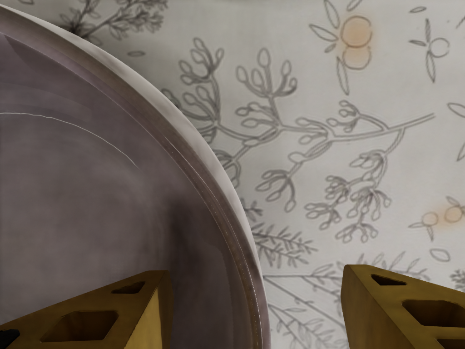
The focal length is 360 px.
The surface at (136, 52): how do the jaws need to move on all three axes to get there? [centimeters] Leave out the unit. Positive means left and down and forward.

[4.0, -4.6, 6.4]

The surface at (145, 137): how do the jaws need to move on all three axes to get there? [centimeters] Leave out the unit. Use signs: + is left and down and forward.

[3.4, -2.5, 3.8]

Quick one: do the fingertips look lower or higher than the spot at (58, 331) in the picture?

Higher.

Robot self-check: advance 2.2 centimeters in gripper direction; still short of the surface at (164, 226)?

Yep.

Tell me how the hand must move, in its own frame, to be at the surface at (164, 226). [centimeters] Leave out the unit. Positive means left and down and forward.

[3.1, 1.1, 3.8]

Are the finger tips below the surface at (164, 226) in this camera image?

Yep.

